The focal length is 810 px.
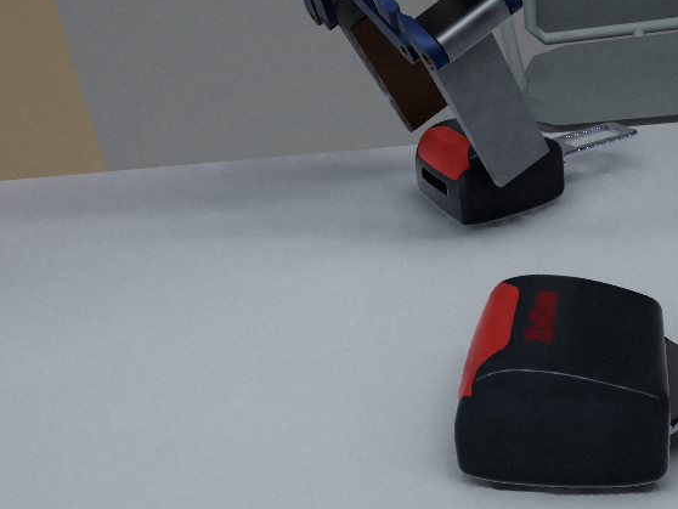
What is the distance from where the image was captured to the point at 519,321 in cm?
18.8

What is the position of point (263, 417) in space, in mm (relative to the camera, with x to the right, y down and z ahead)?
(-21, 45, 223)

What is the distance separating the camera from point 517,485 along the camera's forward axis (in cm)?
18.3

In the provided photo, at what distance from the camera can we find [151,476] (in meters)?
0.21

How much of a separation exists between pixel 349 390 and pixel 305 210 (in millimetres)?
144

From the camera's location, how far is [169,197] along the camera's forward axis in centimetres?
40.8

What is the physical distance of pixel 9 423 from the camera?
243 mm

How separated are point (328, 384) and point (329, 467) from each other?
0.119 feet

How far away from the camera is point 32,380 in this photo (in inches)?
10.37

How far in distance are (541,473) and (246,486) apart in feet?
0.23

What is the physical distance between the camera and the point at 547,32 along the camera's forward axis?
70.12 inches

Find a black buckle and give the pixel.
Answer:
[578,365]

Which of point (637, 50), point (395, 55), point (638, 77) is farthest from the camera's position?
point (637, 50)

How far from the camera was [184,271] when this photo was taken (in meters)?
0.32

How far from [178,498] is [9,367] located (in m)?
0.11

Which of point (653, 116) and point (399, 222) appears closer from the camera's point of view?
point (399, 222)

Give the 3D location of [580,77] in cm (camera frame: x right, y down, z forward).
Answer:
(43.5, -32.0, 146.9)

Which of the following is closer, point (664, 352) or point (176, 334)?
point (664, 352)
